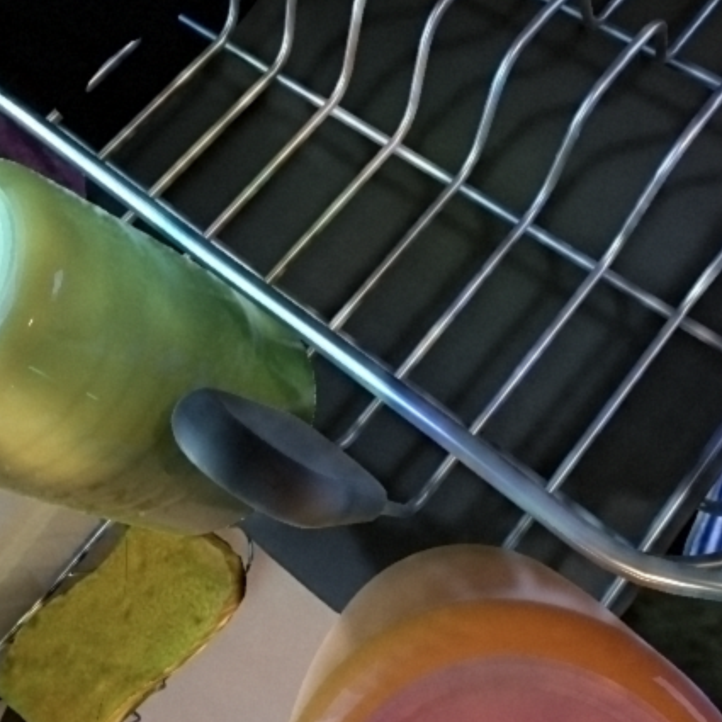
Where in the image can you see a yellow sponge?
(192, 588)

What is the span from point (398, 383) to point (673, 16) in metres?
0.234

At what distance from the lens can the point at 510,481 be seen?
0.100 m

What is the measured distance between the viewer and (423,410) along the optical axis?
109 millimetres

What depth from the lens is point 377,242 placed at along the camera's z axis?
235 millimetres

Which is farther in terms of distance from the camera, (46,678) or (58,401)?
(46,678)

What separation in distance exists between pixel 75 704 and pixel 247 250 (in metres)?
0.226

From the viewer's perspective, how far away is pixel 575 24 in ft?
0.818

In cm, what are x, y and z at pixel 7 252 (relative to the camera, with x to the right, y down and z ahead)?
(-5.7, -1.7, 10.3)

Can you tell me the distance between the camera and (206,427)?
0.095 metres

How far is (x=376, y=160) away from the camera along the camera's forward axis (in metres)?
0.217

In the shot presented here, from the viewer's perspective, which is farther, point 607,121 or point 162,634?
point 162,634

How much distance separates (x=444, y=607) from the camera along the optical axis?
0.212ft

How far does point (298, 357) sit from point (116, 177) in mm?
61

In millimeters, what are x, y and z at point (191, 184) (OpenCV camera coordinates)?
(-72, -75, 265)

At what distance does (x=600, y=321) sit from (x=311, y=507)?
0.150 meters

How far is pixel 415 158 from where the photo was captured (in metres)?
0.219

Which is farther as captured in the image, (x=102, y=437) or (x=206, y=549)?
(x=206, y=549)
